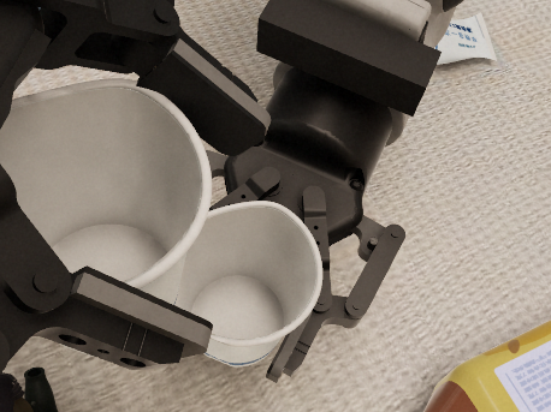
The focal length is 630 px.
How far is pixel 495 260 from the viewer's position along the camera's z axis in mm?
482

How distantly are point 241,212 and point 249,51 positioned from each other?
0.303 metres

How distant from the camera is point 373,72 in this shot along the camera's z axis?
31.4cm

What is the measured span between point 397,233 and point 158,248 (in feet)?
0.471

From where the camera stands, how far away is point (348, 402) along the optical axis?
405 mm

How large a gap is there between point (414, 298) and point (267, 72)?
0.241m

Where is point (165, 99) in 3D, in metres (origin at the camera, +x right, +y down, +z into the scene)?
(-0.033, -0.032, 0.191)

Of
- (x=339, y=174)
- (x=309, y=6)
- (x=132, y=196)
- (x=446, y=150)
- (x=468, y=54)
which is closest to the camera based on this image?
(x=132, y=196)

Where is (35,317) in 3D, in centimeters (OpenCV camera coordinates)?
(-5.1, 2.4, 13.6)

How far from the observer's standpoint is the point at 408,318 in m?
0.444

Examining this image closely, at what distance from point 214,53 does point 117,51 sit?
39.3 centimetres

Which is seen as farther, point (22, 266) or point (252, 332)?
point (252, 332)

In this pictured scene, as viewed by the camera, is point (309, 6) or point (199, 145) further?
point (309, 6)

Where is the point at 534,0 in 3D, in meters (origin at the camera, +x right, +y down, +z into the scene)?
(0.280, -0.222, 0.678)

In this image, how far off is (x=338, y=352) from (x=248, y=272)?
101 millimetres

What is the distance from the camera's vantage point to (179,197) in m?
0.215

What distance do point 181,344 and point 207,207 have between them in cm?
4.0

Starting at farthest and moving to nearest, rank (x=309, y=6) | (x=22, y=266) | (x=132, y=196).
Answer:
(x=309, y=6)
(x=132, y=196)
(x=22, y=266)

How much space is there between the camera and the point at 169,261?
0.167 m

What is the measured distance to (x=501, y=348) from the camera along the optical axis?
1.248ft

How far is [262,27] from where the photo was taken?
0.322 m

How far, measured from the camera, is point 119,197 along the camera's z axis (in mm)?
242

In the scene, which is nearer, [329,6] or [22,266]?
[22,266]
